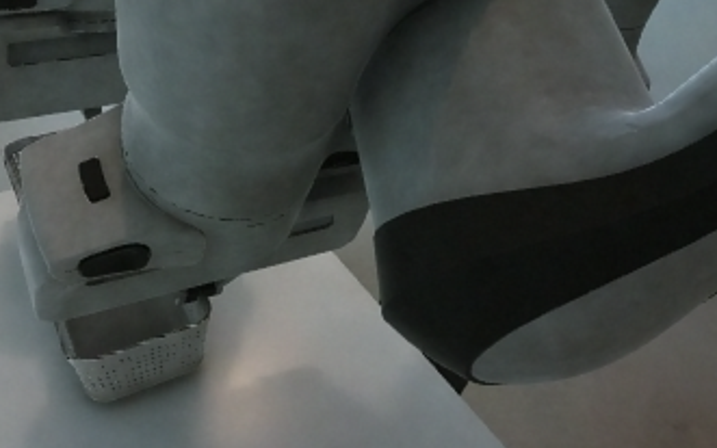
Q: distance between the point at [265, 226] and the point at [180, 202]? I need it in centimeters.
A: Roughly 4cm.
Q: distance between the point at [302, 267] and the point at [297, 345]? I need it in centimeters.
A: Roughly 8cm.
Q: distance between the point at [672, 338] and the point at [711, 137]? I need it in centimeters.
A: Roughly 168cm.
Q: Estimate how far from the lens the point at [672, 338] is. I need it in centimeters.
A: Roughly 161cm.
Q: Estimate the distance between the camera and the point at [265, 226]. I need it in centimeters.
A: Roughly 25cm.
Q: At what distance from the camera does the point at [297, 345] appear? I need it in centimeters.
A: Roughly 43cm.
